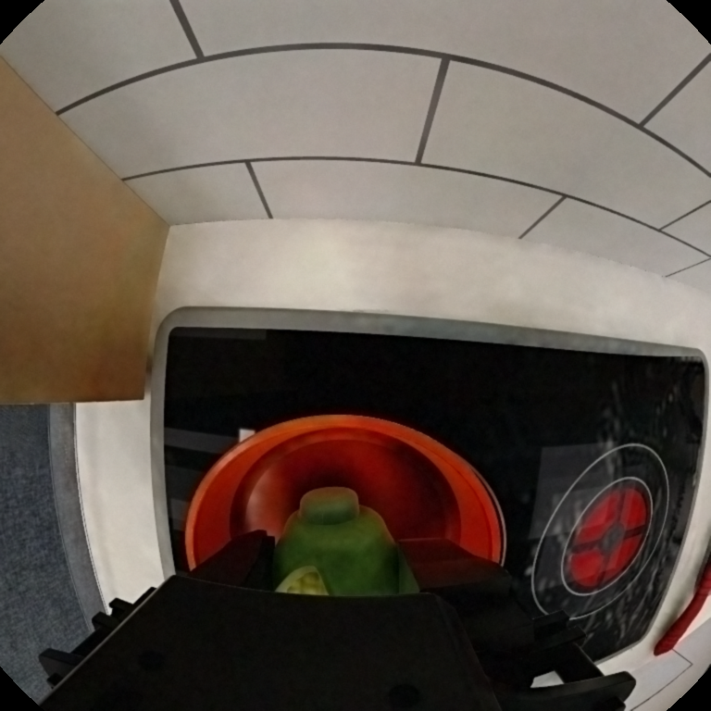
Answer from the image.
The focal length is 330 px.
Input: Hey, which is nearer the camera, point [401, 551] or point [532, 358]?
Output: Point [401, 551]
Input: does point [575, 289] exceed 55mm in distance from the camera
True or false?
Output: True
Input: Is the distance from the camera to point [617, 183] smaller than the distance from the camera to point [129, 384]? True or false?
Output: True
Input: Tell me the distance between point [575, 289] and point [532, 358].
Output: Roughly 41mm
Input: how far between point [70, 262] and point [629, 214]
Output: Roughly 178mm
